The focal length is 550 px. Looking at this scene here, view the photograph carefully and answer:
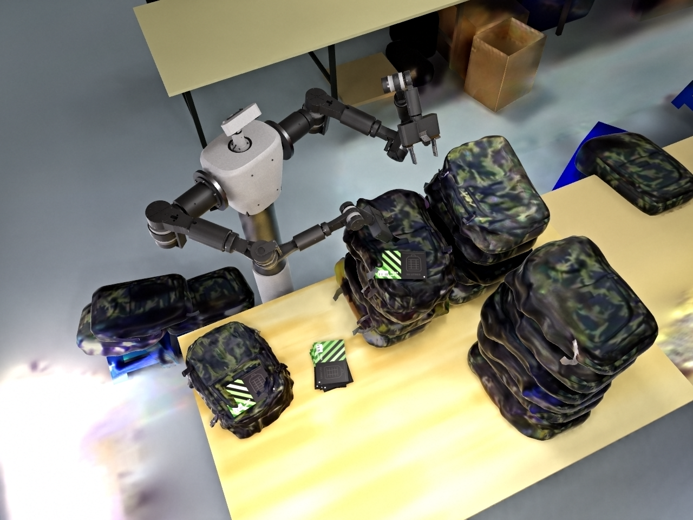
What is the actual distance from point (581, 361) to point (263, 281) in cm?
148.1

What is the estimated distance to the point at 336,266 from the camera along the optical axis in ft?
8.486

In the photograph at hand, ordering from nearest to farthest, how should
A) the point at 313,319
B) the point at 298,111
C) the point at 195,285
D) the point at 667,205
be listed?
the point at 298,111 → the point at 313,319 → the point at 667,205 → the point at 195,285

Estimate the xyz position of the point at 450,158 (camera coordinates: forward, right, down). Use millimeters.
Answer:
(2285, 433, -420)

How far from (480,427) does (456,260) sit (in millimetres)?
693

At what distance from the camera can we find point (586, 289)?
72.74 inches

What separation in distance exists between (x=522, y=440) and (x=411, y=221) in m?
0.984

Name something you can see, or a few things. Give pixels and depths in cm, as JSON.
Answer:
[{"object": "backpack", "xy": [595, 304], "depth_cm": 182.2}]

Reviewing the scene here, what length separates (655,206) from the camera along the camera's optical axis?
2781 mm

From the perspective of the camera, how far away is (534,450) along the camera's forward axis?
7.101 feet

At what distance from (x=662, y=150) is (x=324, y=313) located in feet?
6.632

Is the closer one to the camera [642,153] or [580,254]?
[580,254]

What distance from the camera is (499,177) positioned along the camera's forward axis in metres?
2.258

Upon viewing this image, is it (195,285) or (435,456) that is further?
(195,285)

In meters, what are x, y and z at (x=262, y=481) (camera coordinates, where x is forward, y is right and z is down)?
(2.134, -0.327, 0.859)

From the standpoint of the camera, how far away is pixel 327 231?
1.943 m

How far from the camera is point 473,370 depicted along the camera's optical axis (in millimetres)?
2340

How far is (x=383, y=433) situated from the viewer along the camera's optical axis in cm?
222.7
